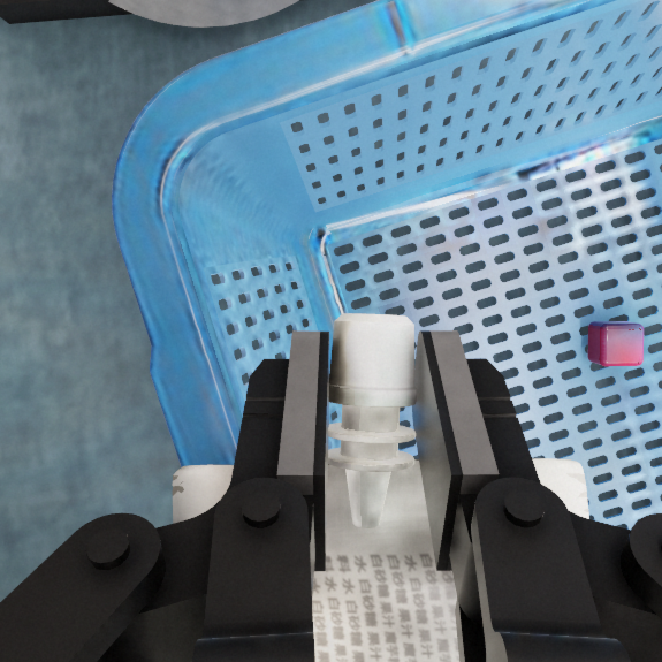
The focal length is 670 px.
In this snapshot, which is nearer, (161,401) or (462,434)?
(462,434)

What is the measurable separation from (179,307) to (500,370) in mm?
143

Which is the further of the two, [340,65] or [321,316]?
[321,316]

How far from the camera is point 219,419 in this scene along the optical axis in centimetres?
17.2

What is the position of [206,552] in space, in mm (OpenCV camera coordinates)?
(-16, 29, 87)

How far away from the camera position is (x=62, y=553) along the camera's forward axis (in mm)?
81

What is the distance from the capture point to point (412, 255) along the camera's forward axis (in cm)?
26.3

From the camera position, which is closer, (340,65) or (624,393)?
(340,65)

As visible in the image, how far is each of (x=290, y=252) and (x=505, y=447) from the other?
16.2 cm

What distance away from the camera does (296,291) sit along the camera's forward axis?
24.7 cm

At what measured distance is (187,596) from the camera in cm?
8.2

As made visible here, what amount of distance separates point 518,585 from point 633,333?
0.635 ft

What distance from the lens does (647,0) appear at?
0.556ft

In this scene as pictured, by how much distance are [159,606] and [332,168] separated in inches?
6.45

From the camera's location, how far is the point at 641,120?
0.254m

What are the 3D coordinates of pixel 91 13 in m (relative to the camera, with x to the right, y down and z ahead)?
(-0.093, -0.123, 0.260)

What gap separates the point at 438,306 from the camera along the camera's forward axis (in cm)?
26.4
